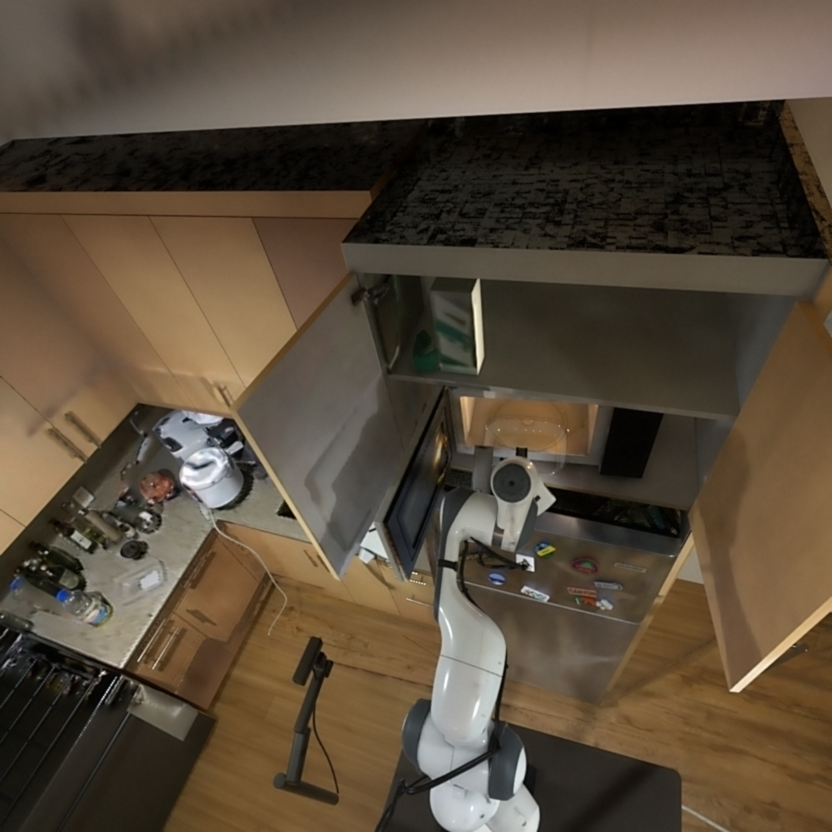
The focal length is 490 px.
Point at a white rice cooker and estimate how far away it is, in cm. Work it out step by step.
Pixel: (215, 477)
Endpoints: (194, 453), (228, 502)
Size in pixels = √((228 - 194)² + (502 - 453)²) = 60 px
Physical size ≈ 29.6 cm
Depth = focal length × physical size / size in pixels = 490 × 29.6 / 60 = 241.7 cm
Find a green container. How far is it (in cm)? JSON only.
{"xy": [424, 342], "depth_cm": 117.7}
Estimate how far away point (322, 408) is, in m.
1.02
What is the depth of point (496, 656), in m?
0.82
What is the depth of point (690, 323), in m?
1.23
